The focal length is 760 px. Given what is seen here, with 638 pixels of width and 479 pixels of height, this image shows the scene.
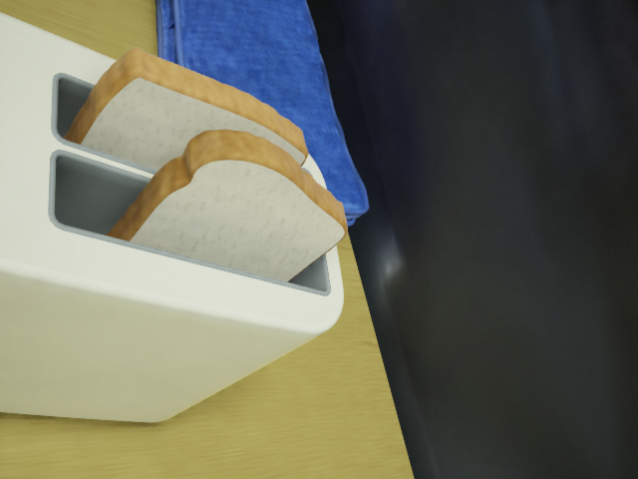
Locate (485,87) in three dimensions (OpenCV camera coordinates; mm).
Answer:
(133, -121, 604)

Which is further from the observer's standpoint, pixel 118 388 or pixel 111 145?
pixel 118 388

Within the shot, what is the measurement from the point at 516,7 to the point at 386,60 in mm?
207

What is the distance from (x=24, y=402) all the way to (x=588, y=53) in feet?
1.294

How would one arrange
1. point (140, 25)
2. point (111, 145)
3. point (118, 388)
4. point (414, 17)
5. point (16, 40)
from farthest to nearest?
point (414, 17) → point (140, 25) → point (118, 388) → point (111, 145) → point (16, 40)

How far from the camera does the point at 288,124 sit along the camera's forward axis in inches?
15.09

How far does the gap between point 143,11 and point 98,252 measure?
40.3 cm

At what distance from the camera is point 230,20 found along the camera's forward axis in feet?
2.242

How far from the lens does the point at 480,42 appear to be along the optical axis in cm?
60.4

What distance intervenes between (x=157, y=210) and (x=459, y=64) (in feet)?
1.242

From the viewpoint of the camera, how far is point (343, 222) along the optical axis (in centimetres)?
37.7

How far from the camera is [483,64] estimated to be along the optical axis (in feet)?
1.980

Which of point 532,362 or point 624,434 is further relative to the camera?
point 532,362

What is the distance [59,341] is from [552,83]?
36.9cm

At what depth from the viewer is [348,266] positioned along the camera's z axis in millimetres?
697

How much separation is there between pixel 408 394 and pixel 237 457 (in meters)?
0.226

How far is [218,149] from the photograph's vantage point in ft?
1.039

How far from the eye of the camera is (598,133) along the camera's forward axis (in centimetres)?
48.0

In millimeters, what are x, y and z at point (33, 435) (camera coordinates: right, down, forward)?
(-161, 111, 427)

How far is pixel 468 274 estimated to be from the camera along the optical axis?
0.627m

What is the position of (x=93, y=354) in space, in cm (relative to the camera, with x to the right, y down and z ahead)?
(-10.6, 5.4, 35.5)

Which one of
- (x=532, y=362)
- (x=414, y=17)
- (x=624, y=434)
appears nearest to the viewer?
(x=624, y=434)

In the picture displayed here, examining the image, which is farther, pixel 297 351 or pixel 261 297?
pixel 297 351
